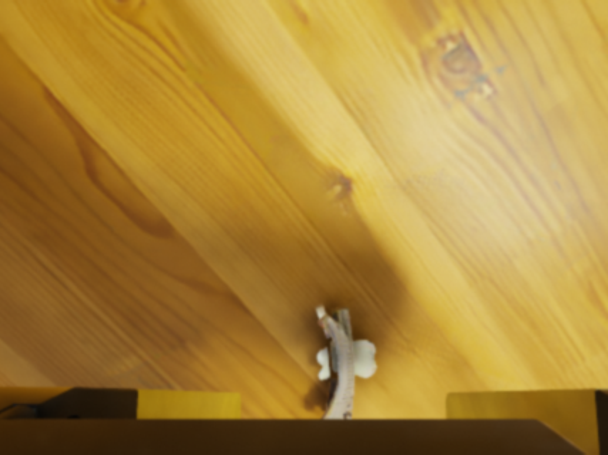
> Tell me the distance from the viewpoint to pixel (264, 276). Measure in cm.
I'd estimate 13.4 cm.
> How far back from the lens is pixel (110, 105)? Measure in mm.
Roughly 120 mm.
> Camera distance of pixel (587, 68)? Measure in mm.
Roughly 108 mm.
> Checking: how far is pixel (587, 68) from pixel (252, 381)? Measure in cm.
My estimate is 17.6 cm.
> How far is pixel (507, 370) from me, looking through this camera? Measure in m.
About 0.139 m.
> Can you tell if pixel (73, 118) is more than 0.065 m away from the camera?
Yep.
